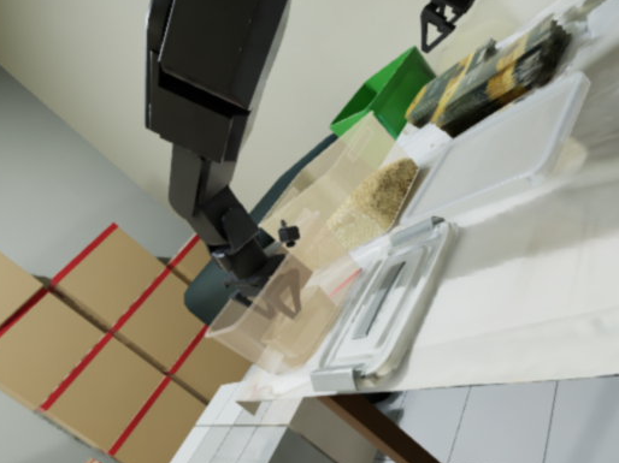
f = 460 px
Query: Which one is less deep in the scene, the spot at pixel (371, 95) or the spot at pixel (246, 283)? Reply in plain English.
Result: The spot at pixel (246, 283) sits closer.
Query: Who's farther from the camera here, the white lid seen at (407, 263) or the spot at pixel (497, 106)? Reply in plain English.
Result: I think the spot at pixel (497, 106).
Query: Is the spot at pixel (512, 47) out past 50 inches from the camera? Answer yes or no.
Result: No.
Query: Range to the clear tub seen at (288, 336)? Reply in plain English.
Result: Approximately 25.3 inches.
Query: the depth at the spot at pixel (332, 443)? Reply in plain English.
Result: 59.2 inches.
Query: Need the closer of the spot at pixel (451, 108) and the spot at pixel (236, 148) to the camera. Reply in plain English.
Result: I'd say the spot at pixel (236, 148).
